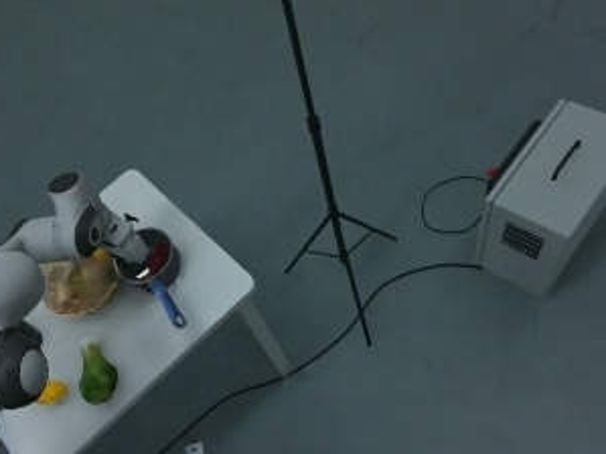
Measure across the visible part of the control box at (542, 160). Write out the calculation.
Physical size ≈ 59.7 cm
Opposite edges: (474, 260), (580, 105)
Apparent size = √((580 − 474)² + (260 − 105)²) = 188 px
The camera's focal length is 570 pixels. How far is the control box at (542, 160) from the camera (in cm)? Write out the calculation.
Depth = focal length × physical size / apparent size = 570 × 59.7 / 188 = 181.0 cm
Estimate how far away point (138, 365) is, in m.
1.41
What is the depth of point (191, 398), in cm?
213.7
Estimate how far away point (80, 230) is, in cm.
113.8
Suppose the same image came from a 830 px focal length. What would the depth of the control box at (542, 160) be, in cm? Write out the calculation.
Depth = focal length × physical size / apparent size = 830 × 59.7 / 188 = 263.6 cm
